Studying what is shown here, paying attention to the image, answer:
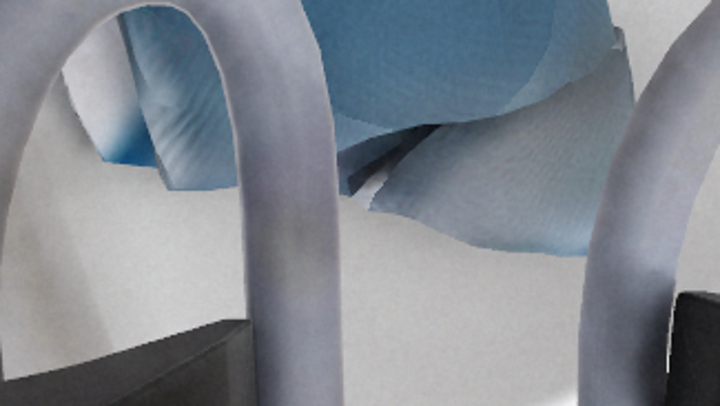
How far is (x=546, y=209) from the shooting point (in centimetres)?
25.6

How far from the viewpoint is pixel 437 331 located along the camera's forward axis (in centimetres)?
30.0

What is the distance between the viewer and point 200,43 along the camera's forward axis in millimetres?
217

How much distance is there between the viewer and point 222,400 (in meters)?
0.091

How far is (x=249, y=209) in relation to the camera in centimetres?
10.4

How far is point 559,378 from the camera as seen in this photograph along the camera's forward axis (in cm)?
32.1

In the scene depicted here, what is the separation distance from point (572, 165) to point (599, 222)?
15.4cm

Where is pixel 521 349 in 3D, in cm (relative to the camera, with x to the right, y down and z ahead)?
(4.1, 3.7, 31.2)

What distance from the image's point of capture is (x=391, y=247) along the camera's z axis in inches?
11.21

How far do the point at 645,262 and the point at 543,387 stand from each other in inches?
8.79

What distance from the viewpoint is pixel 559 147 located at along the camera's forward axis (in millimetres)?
253

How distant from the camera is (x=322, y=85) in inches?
4.01

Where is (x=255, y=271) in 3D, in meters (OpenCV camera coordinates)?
(-0.009, 0.006, 0.105)

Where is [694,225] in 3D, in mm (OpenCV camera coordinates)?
(87, 6, 318)

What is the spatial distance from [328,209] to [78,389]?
0.133 ft

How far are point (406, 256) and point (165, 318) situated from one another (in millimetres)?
58
